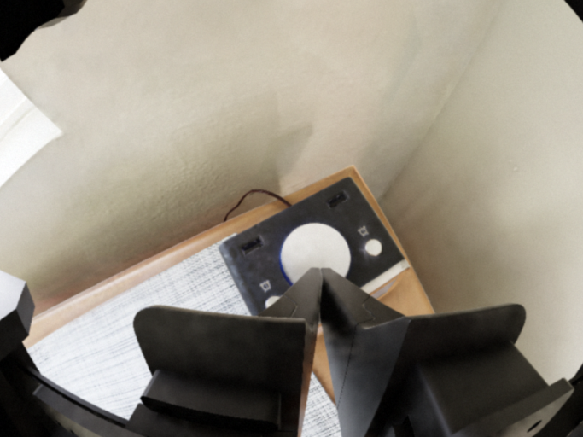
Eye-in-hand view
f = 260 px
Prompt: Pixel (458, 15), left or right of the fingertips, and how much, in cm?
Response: 16.4 cm right

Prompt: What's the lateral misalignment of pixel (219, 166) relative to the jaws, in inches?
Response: 3.9 in left

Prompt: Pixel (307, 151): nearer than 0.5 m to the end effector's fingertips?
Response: Yes

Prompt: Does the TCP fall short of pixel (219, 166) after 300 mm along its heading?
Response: No

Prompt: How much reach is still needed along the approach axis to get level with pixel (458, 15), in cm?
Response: Around 13.7 cm

